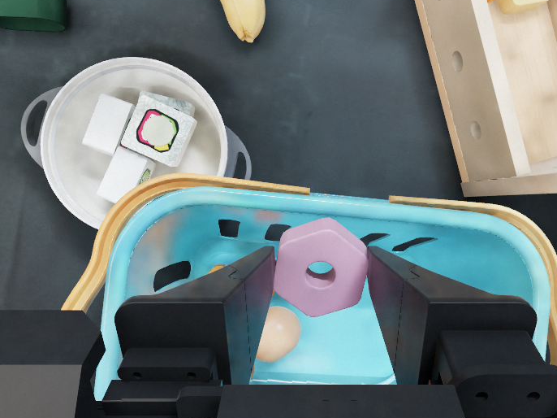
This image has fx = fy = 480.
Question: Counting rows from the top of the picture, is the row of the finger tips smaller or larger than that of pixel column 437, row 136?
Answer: larger

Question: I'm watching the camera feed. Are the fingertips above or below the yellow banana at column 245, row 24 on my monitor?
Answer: below

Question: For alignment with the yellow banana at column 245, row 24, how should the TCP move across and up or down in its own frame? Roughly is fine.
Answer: 5 cm to the left; 7 cm up

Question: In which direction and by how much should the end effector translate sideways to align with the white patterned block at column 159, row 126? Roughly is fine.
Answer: 11 cm to the left

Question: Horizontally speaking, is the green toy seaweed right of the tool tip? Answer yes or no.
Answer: no

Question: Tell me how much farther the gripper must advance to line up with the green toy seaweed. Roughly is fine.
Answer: 19 cm

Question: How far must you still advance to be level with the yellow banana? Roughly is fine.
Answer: 21 cm

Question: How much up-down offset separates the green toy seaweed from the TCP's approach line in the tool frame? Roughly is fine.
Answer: 8 cm up

